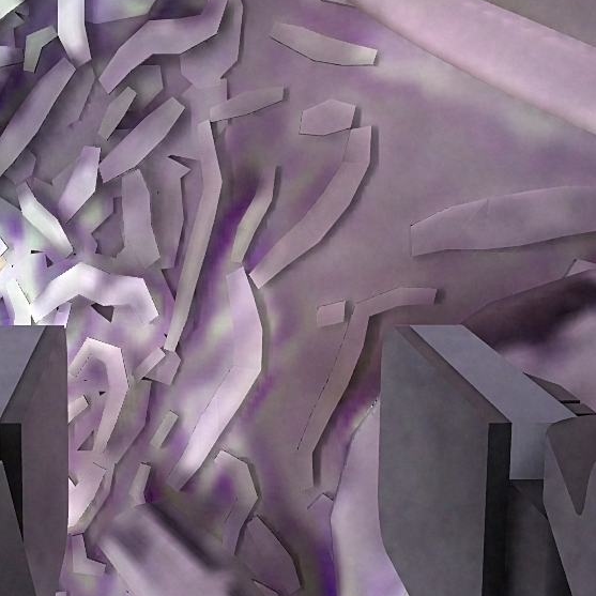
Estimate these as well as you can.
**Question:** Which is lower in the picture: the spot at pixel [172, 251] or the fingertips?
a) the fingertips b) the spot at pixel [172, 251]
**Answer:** a) the fingertips

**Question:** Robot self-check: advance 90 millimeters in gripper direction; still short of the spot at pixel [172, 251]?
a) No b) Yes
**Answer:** b) Yes

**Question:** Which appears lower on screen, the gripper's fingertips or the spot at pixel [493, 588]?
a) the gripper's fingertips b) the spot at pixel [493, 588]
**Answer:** b) the spot at pixel [493, 588]

